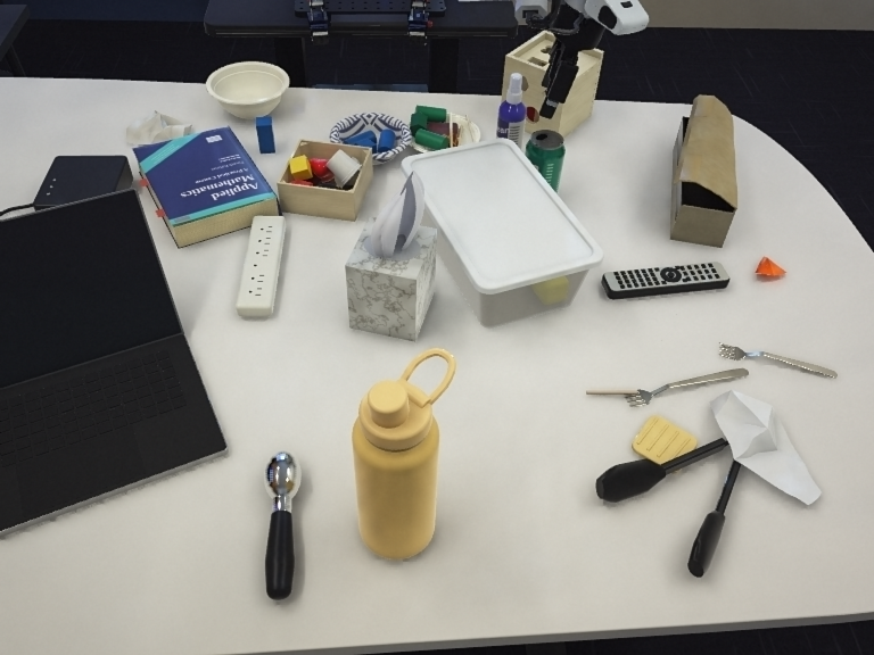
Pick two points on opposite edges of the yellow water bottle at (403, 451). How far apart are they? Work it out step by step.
Actual span ≈ 8.6 cm
Edge pixels: (352, 445), (437, 456)
Apparent span = √((437 - 352)² + (456 - 445)²) = 86 px
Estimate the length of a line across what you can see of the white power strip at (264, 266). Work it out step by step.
Actual span ≈ 5.3 cm
Edge pixels: (244, 263), (278, 268)
Apparent span = √((278 - 244)² + (268 - 263)²) = 34 px
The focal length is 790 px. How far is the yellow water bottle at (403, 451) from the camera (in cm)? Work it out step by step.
Distance = focal length × actual span / apparent span = 790 × 8.6 / 86 = 79.0 cm
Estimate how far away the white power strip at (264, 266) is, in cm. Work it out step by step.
Distance = focal length × actual span / apparent span = 790 × 5.3 / 34 = 123.1 cm
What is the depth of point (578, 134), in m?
1.53
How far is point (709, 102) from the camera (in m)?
1.42
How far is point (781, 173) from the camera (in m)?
1.46
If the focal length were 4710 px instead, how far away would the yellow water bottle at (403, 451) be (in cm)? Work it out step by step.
Distance = focal length × actual span / apparent span = 4710 × 8.6 / 86 = 471.0 cm
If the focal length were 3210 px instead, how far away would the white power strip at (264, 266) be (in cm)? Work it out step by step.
Distance = focal length × actual span / apparent span = 3210 × 5.3 / 34 = 500.4 cm
